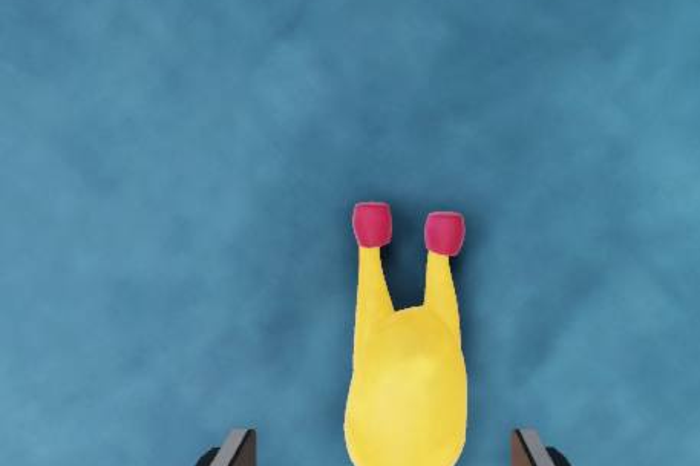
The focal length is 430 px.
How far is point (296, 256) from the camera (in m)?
0.171
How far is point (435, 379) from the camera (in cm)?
13.8
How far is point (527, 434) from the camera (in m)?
0.136
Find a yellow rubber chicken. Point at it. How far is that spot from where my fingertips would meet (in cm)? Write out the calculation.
Where the fingertips would meet: pixel (384, 444), depth ≈ 14.8 cm
Yellow rubber chicken: pixel (428, 385), depth ≈ 13.7 cm
Ahead = object depth - fingertip depth = 13.7 - 14.8 = -1.1 cm
Right of the fingertips ≈ 1.4 cm
Down from the fingertips ≈ -2.6 cm
Distance = √(ahead² + right² + down²) = √((-1.1)² + 1.4² + (-2.6)²) = 3.2 cm
